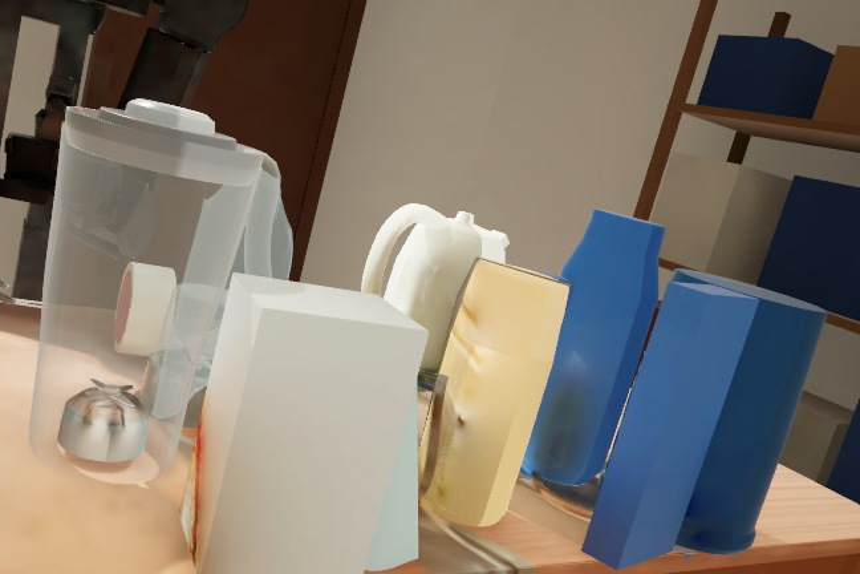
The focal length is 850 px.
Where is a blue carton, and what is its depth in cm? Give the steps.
Pixel: (696, 360)
Edge pixels: (621, 568), (715, 285)
Span in pixels = √((715 - 621)² + (568 - 285)²) = 298 px
Real span ≈ 23.5 cm
Distance = focal length × real span / span in pixels = 850 × 23.5 / 298 = 67.0 cm
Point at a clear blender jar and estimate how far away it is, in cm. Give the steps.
Pixel: (143, 316)
Edge pixels: (142, 480), (186, 109)
Span in pixels = √((186 - 142)² + (480 - 109)²) = 374 px
Real span ≈ 26.8 cm
Distance = focal length × real span / span in pixels = 850 × 26.8 / 374 = 60.9 cm
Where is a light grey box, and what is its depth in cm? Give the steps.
Pixel: (274, 497)
Edge pixels: (200, 414), (395, 458)
Span in pixels = √((395 - 200)² + (458 - 414)²) = 200 px
Real span ≈ 13.2 cm
Distance = focal length × real span / span in pixels = 850 × 13.2 / 200 = 56.1 cm
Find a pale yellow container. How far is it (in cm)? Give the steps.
Pixel: (485, 416)
Edge pixels: (435, 381), (538, 408)
Span in pixels = √((538 - 435)² + (408 - 381)²) = 106 px
Real span ≈ 8.8 cm
Distance = focal length × real span / span in pixels = 850 × 8.8 / 106 = 70.6 cm
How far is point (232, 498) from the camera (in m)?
0.511
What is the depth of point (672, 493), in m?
0.697
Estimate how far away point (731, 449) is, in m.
0.731
